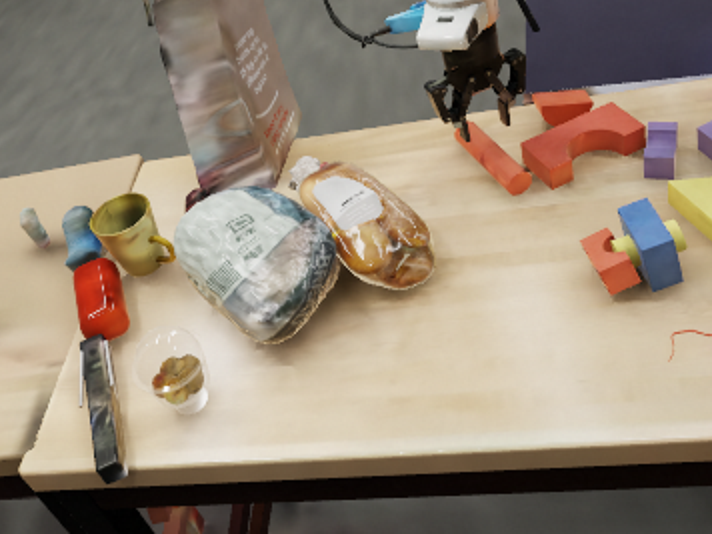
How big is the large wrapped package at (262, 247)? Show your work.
Real size ~ 17.2 cm
Opposite edges: (212, 306), (299, 205)
Size in the image = sqrt((299 - 212)**2 + (306 - 205)**2) = 133 px
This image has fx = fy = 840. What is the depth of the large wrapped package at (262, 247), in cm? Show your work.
Depth = focal length * real size / size in the image = 840 * 17.2 / 133 = 108.6 cm
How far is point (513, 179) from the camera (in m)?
1.130
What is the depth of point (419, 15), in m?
1.124
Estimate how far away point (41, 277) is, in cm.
128.5
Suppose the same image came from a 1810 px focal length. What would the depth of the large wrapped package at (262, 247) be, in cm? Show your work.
Depth = focal length * real size / size in the image = 1810 * 17.2 / 133 = 234.1 cm
